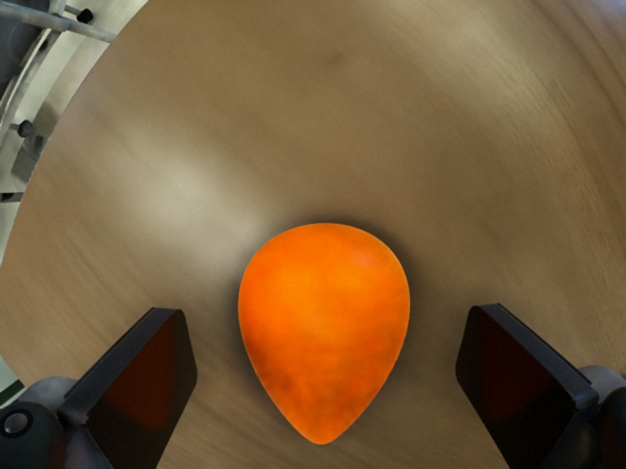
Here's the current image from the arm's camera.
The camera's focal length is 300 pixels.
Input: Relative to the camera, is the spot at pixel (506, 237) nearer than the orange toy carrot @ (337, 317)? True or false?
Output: False
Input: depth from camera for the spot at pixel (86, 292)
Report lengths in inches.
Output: Approximately 3 inches
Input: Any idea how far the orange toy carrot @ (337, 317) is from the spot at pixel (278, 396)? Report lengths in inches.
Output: Approximately 1 inch
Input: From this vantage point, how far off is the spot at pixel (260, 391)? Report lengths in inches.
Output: Approximately 3 inches
